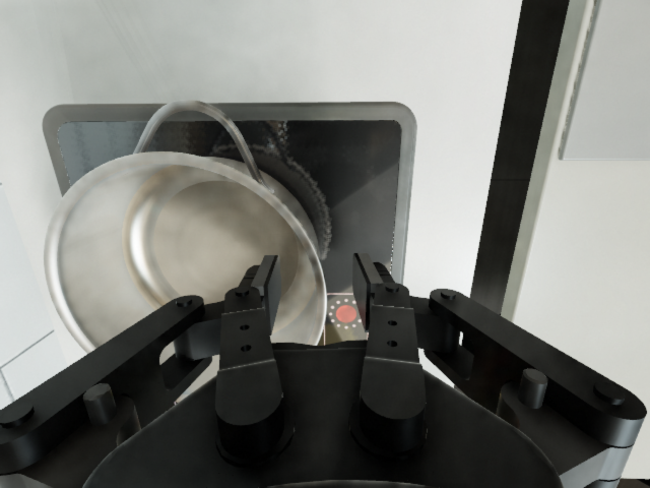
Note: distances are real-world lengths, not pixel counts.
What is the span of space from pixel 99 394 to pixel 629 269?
0.431 meters

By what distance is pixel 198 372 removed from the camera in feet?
0.349

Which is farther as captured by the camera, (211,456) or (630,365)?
(630,365)

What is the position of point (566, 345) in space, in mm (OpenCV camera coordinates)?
(267, 112, 347)

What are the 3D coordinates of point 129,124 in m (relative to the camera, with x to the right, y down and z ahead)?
(-0.101, -0.061, 0.161)

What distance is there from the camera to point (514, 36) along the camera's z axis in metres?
0.145

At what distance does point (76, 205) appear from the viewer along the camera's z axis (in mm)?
126

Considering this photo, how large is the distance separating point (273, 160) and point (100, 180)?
7.7 centimetres

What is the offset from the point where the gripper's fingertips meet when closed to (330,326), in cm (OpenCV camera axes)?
(0.7, 3.7, 4.6)

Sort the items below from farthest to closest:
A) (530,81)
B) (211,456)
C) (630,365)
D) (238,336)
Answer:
1. (530,81)
2. (630,365)
3. (238,336)
4. (211,456)

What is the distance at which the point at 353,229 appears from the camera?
6.94 inches

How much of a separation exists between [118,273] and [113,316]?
23 mm

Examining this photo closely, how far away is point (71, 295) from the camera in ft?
0.469

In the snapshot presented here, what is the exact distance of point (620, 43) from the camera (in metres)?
0.243

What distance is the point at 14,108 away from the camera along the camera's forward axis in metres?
0.164

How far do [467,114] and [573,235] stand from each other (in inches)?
9.11

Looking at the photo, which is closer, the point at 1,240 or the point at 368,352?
the point at 368,352

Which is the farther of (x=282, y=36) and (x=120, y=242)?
(x=120, y=242)

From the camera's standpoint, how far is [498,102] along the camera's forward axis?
154 mm

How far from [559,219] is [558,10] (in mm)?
557

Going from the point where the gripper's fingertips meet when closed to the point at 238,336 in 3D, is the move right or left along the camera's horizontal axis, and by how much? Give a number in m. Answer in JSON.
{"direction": "left", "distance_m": 0.018}

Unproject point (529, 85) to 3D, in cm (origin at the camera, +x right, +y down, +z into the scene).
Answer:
(41.7, -32.2, 64.0)

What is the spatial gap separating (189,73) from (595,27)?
0.299 metres

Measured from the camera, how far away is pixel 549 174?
0.285 m

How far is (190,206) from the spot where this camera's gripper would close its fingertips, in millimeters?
83

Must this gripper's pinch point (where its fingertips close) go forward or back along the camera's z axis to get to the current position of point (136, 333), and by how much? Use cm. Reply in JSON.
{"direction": "back", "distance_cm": 6.4}

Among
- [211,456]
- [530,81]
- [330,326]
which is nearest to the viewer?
[211,456]
